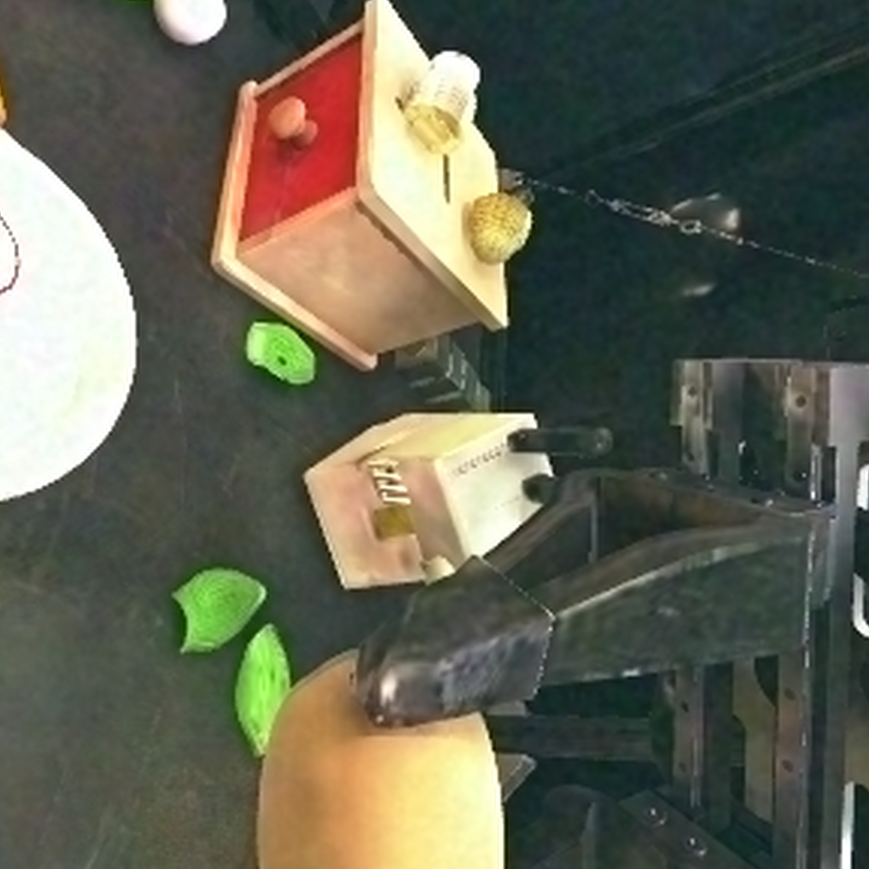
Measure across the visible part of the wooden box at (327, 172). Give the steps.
Physical size ≈ 19.2 cm
Opposite edges: (266, 81), (436, 334)
Size in pixels = √((436 - 266)² + (334 - 81)²) = 305 px
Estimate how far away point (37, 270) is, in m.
0.238
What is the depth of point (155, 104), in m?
0.370
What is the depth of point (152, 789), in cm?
27.1
